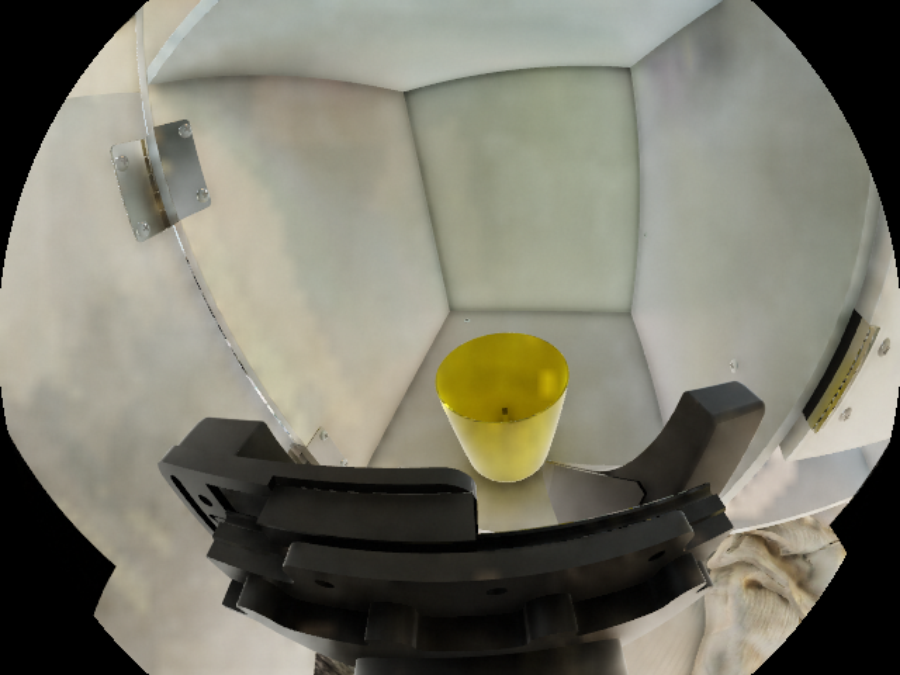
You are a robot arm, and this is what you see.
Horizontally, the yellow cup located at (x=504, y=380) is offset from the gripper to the right.
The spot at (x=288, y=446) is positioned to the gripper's left.
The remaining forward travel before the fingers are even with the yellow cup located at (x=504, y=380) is 3.3 inches.
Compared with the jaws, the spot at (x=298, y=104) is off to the left.
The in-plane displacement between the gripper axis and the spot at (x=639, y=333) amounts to 7.8 inches to the right and 0.3 inches up.
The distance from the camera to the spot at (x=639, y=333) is 11.9 inches.
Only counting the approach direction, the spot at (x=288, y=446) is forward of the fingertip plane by 0.8 inches.
